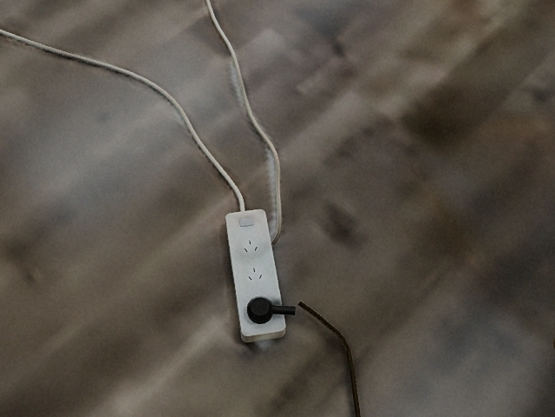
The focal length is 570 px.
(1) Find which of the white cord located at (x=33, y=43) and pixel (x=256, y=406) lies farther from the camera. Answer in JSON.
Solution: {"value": "white cord located at (x=33, y=43)"}
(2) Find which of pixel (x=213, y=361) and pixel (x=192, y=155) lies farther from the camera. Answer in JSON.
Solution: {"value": "pixel (x=192, y=155)"}
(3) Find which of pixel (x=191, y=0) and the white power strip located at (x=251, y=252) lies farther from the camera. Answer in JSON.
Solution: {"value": "pixel (x=191, y=0)"}
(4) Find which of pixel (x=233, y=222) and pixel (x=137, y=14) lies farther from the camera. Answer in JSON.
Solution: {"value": "pixel (x=137, y=14)"}
